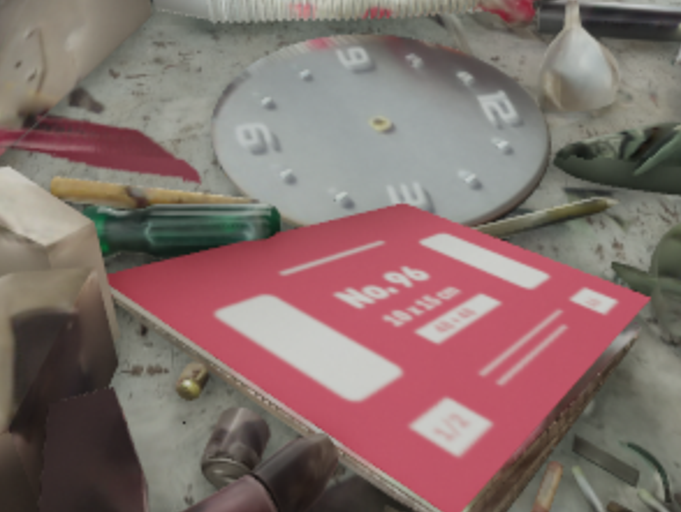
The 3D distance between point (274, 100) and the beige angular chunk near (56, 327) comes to 24.9 centimeters.
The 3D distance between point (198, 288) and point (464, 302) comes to 12.2 centimeters.
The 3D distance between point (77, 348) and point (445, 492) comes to 15.4 centimeters.
